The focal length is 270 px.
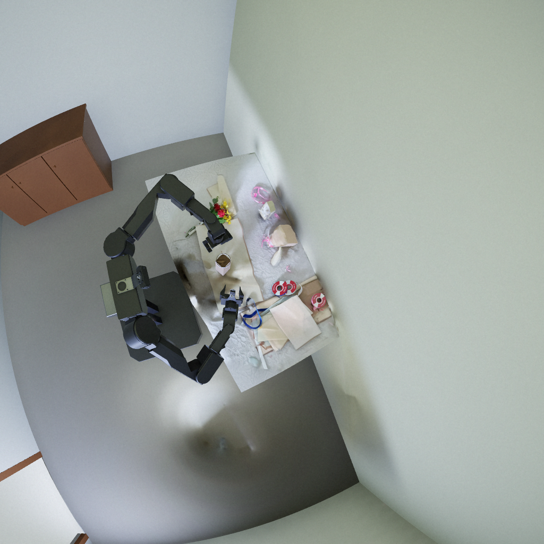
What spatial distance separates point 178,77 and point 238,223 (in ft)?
4.95

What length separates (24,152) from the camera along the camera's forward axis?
54.10 inches

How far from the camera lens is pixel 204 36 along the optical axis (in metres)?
1.49

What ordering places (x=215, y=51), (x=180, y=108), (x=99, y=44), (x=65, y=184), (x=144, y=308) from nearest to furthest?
1. (x=144, y=308)
2. (x=99, y=44)
3. (x=215, y=51)
4. (x=65, y=184)
5. (x=180, y=108)

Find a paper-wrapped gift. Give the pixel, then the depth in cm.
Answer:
[280,234], 160.9 cm

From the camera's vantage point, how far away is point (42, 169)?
5.105 ft

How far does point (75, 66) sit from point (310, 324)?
259.2 cm

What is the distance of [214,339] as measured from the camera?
48.07 inches

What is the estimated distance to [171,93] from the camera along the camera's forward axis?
194.5 centimetres

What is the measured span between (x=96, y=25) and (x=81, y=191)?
1575mm

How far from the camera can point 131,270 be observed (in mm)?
1012

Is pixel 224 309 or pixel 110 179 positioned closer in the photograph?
pixel 224 309

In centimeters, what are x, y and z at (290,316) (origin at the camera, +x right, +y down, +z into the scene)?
(11.0, 27.0, 159.0)

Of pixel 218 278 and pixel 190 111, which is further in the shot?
pixel 190 111

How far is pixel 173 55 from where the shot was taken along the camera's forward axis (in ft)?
5.13

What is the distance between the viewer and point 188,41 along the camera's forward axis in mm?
1485

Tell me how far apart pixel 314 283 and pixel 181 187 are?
3.249ft

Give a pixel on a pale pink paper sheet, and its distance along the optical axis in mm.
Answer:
(299, 317), 1599 mm

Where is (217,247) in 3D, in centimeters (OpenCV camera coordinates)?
(-34.2, -15.1, 163.9)
